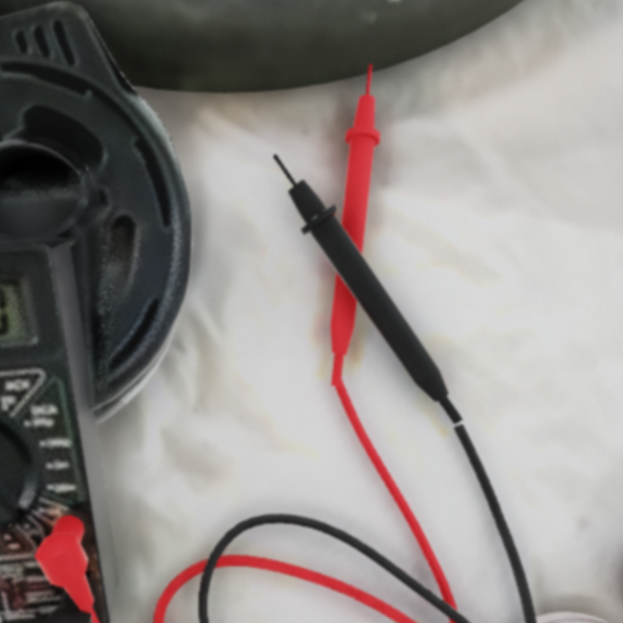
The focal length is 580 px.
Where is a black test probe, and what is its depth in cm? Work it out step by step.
Location: (352, 274)
Endpoints: (275, 154), (455, 424)
Apparent size = sqrt((455 - 275)^2 + (424 - 154)^2) = 324 px
Actual size ≈ 11.6 cm
Depth = focal length * actual size / apparent size = 580 * 11.6 / 324 = 20.8 cm
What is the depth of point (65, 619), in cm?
16.4
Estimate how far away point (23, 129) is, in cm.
19.1
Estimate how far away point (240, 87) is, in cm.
22.6
